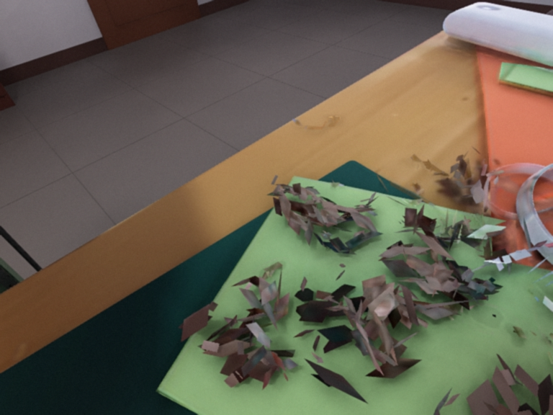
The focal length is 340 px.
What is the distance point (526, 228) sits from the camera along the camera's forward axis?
14.9 centimetres

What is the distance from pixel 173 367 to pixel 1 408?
67 mm

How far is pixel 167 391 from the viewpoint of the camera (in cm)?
12.8

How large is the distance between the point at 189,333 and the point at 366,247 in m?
0.089

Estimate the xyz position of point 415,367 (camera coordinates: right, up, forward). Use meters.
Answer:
(0.050, -0.058, 0.125)

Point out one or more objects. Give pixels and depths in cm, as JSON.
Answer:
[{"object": "white rounded block", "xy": [515, 32], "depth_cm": 27.4}]

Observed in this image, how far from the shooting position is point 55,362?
0.143 meters

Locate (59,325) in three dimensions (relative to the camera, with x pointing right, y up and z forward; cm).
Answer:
(-10.0, -5.4, 15.9)

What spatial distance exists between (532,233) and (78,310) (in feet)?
0.688

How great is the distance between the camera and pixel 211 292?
0.524 ft

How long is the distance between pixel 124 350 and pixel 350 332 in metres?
0.093

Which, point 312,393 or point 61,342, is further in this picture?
point 61,342

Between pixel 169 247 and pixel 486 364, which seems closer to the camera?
pixel 486 364

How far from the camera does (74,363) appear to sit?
0.466ft

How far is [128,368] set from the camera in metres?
0.138

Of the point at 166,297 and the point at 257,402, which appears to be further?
the point at 166,297

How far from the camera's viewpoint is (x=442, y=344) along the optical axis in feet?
0.427

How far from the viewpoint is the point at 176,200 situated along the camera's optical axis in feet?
0.699
